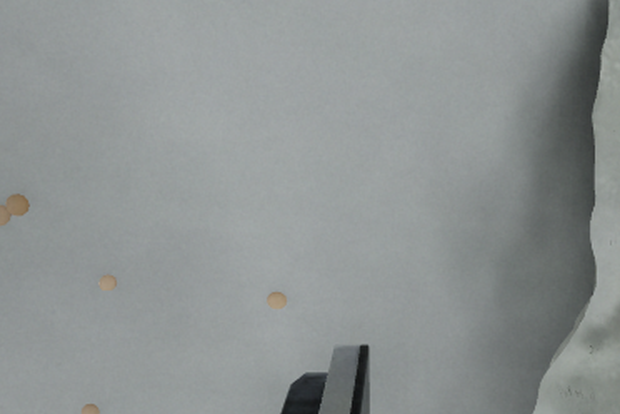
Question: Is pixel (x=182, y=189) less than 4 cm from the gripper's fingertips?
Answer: No

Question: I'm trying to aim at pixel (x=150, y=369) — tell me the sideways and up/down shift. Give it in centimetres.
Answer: Relative to where the gripper currently aims, pixel (x=150, y=369) lies 9.0 cm to the left and 0.9 cm down.

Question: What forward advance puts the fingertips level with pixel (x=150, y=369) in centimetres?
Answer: In the pointing direction, the distance still to close between the jaws and pixel (x=150, y=369) is 1.8 cm.

